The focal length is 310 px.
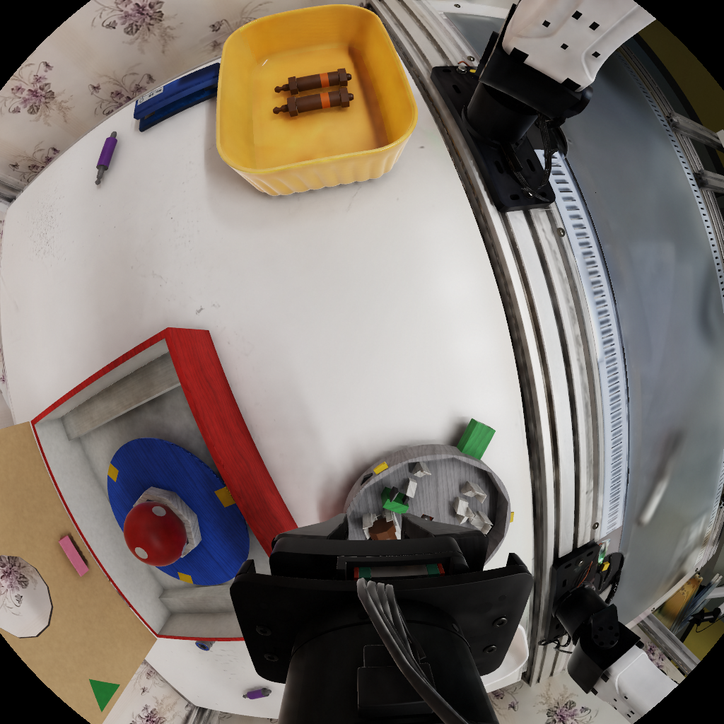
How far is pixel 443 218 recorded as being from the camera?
26.0 cm

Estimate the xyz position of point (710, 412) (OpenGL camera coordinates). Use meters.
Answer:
(0.569, -0.083, -0.272)

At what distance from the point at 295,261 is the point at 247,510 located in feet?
0.687

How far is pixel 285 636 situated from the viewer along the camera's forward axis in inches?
3.04

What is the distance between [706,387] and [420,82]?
0.603m

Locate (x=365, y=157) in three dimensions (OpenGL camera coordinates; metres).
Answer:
(0.003, 0.150, -0.195)

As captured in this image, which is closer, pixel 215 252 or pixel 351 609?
pixel 351 609

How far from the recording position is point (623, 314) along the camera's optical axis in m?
0.261

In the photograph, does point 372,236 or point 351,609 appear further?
point 372,236

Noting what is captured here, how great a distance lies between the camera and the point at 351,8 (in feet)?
0.586

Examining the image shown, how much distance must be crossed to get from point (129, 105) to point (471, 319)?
537 millimetres

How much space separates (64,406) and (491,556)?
449 mm

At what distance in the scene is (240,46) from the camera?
0.195 metres

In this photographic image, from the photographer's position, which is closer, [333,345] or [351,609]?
[351,609]

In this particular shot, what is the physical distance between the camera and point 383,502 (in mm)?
237

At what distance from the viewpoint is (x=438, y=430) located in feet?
0.889

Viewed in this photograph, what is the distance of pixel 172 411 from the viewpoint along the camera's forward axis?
0.264 meters
